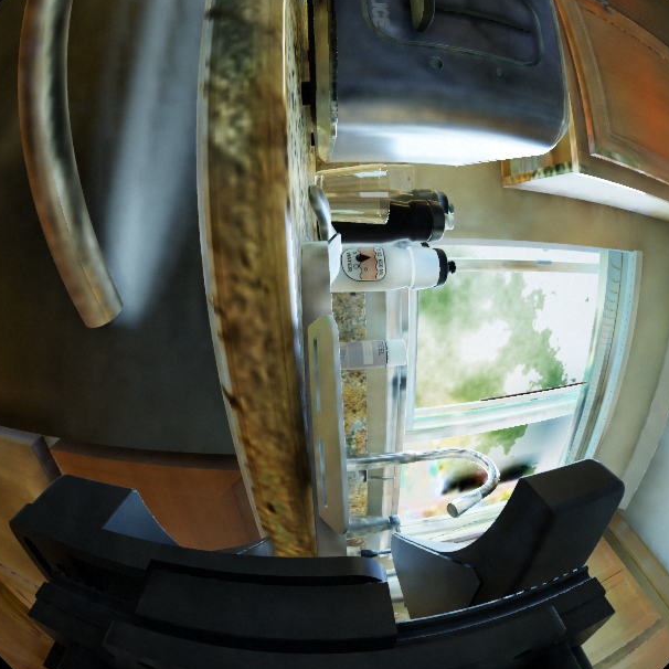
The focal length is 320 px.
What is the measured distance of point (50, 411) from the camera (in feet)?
0.52

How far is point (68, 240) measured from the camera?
0.344 ft

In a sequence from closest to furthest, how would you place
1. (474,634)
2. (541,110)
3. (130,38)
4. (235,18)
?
(474,634)
(235,18)
(130,38)
(541,110)

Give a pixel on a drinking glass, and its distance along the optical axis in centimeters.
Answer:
(371, 197), 36.6 centimeters

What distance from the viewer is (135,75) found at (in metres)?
0.12

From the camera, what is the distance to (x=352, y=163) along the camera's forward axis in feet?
2.14

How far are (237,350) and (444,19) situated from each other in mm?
226

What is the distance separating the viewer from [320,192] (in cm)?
22.1

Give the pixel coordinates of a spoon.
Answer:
[315, 201]

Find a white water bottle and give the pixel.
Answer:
(363, 273)

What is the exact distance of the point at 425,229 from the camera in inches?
18.52

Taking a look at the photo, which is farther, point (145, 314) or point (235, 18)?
point (145, 314)

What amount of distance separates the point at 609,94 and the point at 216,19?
721 mm

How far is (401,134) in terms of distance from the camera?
18.5 centimetres

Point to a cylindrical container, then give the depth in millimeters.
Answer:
[369,352], 680 millimeters

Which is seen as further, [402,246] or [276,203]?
[402,246]

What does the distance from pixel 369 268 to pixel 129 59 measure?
42.8 centimetres

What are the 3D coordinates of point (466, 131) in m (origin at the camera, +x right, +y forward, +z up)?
(0.088, 0.176, 0.136)

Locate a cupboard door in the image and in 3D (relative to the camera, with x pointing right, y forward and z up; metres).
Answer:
(635,113), at (0.615, 0.340, 0.449)

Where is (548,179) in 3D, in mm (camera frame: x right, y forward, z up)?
(447, 522, 323)

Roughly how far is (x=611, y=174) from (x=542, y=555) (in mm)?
705

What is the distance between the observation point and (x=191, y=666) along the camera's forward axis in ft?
0.06
